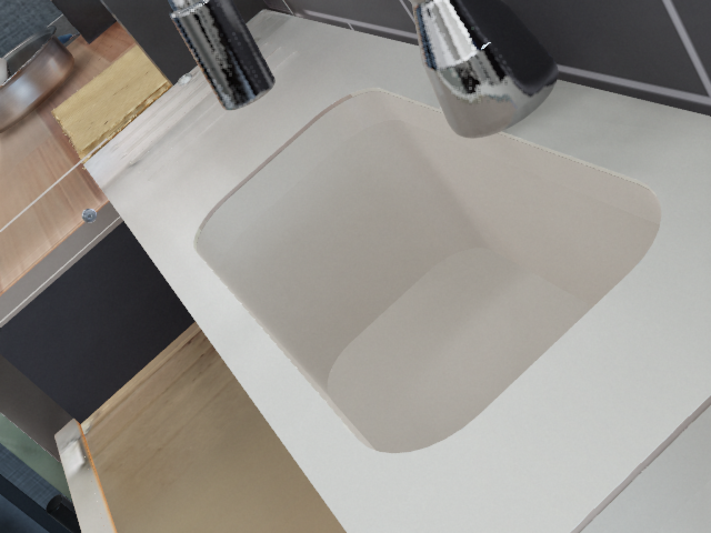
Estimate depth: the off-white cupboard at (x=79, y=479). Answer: 454 mm
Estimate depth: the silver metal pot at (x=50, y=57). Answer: 699 mm
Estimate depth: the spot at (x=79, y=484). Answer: 450 mm
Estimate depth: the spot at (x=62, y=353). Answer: 479 mm
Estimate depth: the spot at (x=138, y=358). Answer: 496 mm
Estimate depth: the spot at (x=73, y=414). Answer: 491 mm
